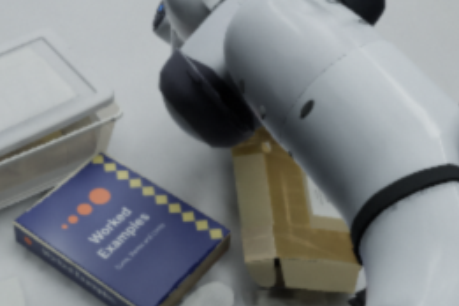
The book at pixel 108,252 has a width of 0.24 metres.
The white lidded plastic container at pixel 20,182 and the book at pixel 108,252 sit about 0.18 metres from each other.
